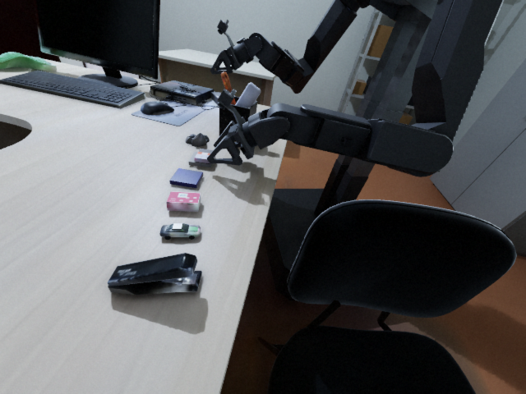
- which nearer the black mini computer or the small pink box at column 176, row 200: small pink box
